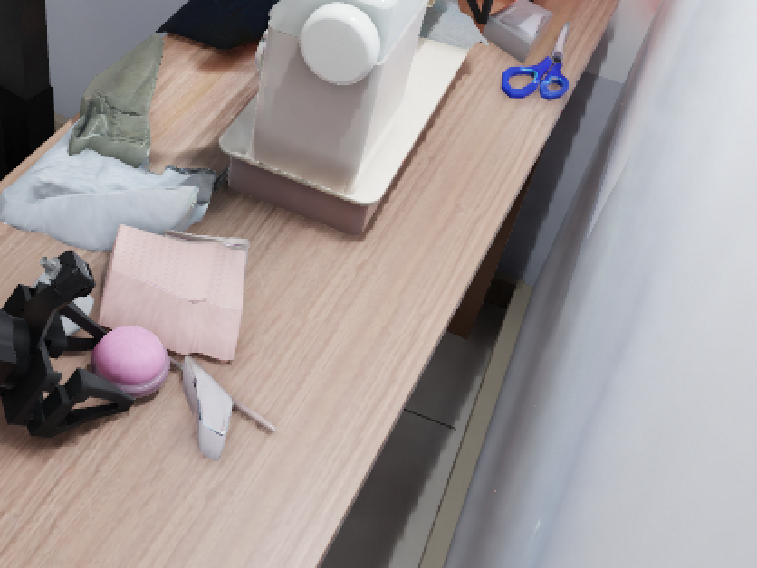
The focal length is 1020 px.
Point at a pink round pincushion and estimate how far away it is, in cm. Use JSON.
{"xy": [145, 355], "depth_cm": 85.4}
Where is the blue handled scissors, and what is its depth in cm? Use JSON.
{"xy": [542, 69], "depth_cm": 127.7}
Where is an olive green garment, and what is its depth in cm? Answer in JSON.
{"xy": [122, 91], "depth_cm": 112.2}
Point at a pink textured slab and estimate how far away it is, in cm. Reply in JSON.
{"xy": [143, 283], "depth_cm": 91.8}
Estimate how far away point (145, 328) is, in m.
0.913
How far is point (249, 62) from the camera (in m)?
1.223
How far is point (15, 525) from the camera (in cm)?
78.2
